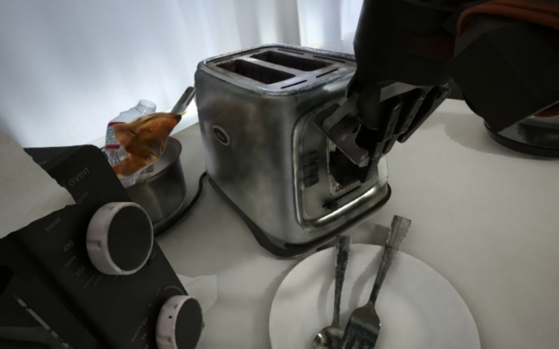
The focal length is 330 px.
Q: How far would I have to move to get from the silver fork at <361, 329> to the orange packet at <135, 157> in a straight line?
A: about 29 cm
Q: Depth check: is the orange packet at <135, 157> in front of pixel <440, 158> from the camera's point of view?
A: yes
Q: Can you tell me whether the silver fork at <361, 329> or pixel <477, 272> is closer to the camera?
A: the silver fork at <361, 329>
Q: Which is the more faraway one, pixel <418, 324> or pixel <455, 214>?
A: pixel <455, 214>
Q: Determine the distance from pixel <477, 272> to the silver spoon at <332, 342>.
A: about 17 cm
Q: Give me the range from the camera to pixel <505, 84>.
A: about 13 cm
